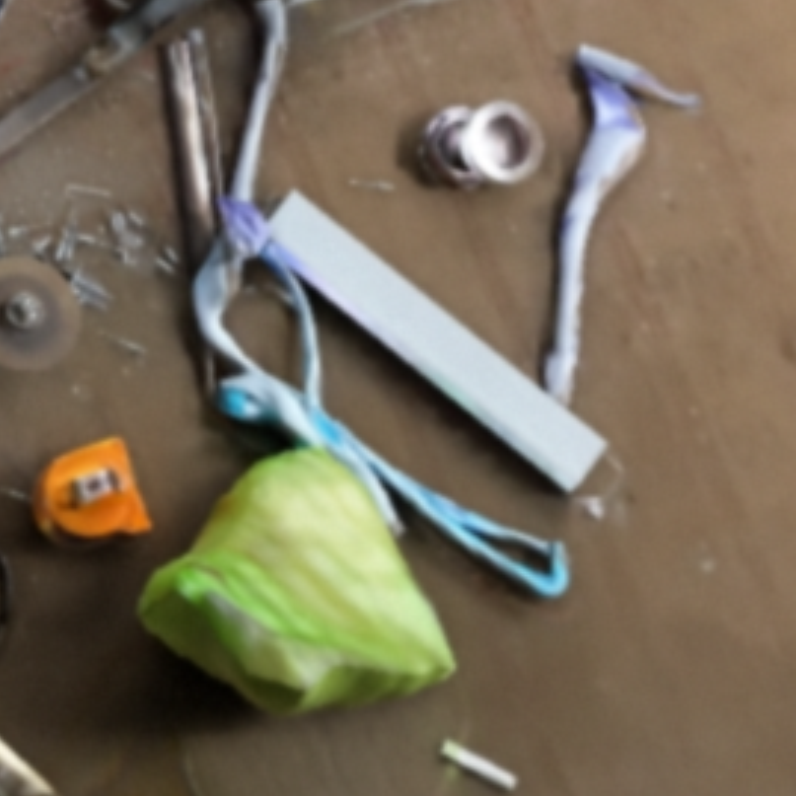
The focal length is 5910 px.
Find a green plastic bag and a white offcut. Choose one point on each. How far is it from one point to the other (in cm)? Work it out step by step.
Green plastic bag: at (318, 587), depth ≈ 446.7 cm
White offcut: at (457, 350), depth ≈ 460.4 cm
Difference across the image ≈ 21.3 cm
Depth difference = 460.4 - 446.7 = 13.7 cm
Distance = √(difference across the image² + depth difference²) = √(21.3² + 13.7²) = 25.3 cm
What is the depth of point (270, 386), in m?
4.553
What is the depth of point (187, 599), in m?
4.372
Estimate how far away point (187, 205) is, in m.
4.592
